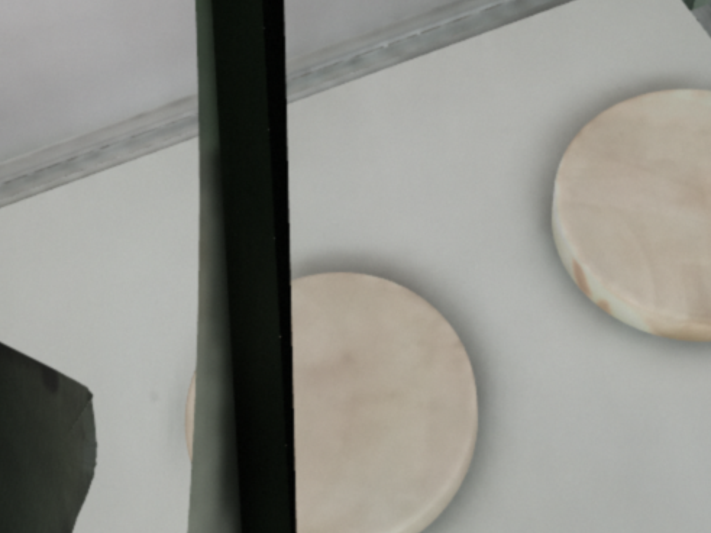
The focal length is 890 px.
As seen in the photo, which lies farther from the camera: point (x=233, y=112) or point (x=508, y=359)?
The farther one is point (x=508, y=359).
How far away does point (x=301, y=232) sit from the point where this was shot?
Point (x=301, y=232) sits about 30.7 centimetres away.
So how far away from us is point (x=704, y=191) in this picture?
About 27.4 centimetres from the camera.
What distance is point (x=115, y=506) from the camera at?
Approximately 26.9 centimetres.
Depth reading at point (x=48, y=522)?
Estimated at 10.6 centimetres.
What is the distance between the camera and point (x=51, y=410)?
Roughly 10.8 centimetres from the viewpoint.
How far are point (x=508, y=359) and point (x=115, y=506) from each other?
That's roughly 12.7 centimetres.
